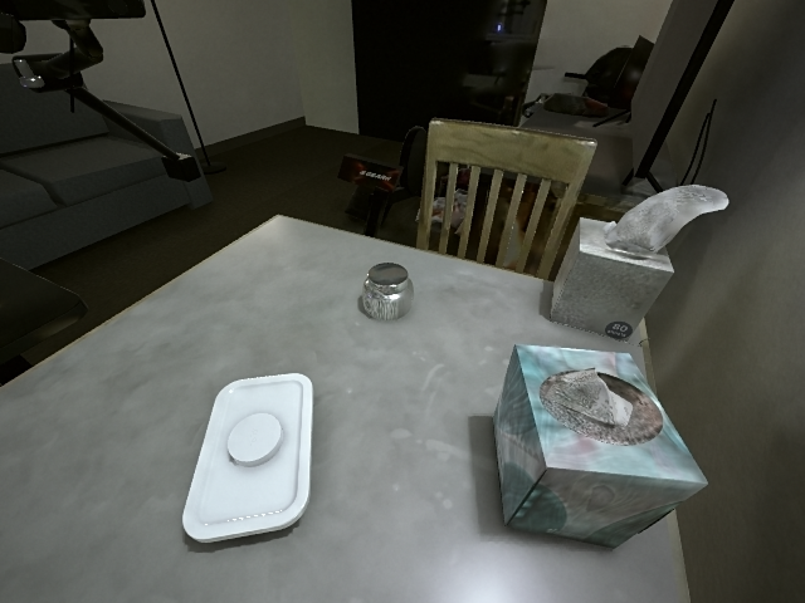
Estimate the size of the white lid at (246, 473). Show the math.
Actual size: about 16.0 cm
Edge pixels: (245, 536), (250, 378)
Apparent size = sqrt((250 - 245)^2 + (536 - 378)^2) = 158 px
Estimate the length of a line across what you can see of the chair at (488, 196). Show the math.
Actual size: about 40.9 cm
Edge pixels: (422, 186), (572, 209)
Apparent size = sqrt((572 - 422)^2 + (209 - 186)^2) = 152 px
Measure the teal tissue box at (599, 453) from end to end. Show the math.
Actual size: about 17.0 cm
Edge pixels: (592, 543), (608, 351)
Apparent size = sqrt((608 - 592)^2 + (543 - 351)^2) = 193 px
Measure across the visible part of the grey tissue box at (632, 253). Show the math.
Actual size: about 15.0 cm
Edge pixels: (582, 217), (668, 280)
Apparent size = sqrt((668 - 582)^2 + (280 - 217)^2) = 107 px
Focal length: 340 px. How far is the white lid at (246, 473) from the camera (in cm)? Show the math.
Distance from the camera = focal length * actual size / apparent size = 340 * 16.0 / 158 = 34.4 cm
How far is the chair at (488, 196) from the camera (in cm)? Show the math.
Distance from the camera = focal length * actual size / apparent size = 340 * 40.9 / 152 = 91.5 cm
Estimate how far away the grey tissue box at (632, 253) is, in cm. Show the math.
Distance from the camera = focal length * actual size / apparent size = 340 * 15.0 / 107 = 47.7 cm
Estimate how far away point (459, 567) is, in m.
0.291
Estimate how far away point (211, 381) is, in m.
0.430
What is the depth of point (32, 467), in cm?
34.5
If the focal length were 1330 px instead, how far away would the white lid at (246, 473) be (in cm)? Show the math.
Distance from the camera = focal length * actual size / apparent size = 1330 * 16.0 / 158 = 134.7 cm
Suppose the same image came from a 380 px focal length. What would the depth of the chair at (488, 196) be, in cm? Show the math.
Distance from the camera = focal length * actual size / apparent size = 380 * 40.9 / 152 = 102.2 cm
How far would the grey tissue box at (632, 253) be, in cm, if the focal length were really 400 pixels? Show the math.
Distance from the camera = focal length * actual size / apparent size = 400 * 15.0 / 107 = 56.1 cm
